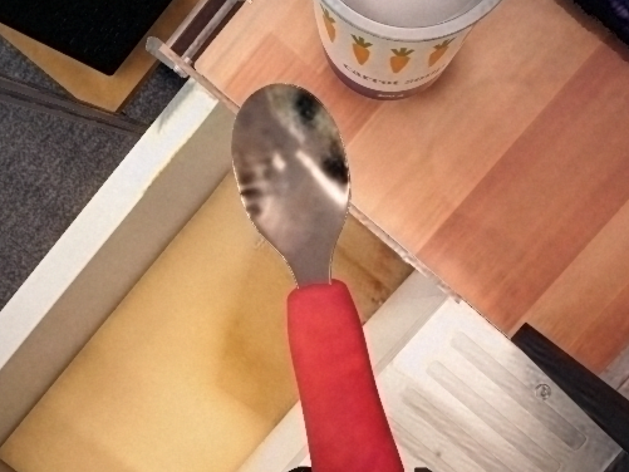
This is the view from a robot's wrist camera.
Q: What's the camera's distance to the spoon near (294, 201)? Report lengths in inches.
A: roughly 4.2 inches
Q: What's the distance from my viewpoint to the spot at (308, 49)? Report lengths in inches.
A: roughly 7.3 inches
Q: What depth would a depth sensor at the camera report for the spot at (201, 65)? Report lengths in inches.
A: roughly 7.5 inches
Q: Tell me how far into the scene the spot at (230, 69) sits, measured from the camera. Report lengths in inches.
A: roughly 7.5 inches
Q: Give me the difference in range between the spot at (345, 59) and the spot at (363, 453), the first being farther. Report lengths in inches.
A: roughly 1.9 inches
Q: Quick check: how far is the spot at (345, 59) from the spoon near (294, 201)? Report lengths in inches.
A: roughly 2.8 inches
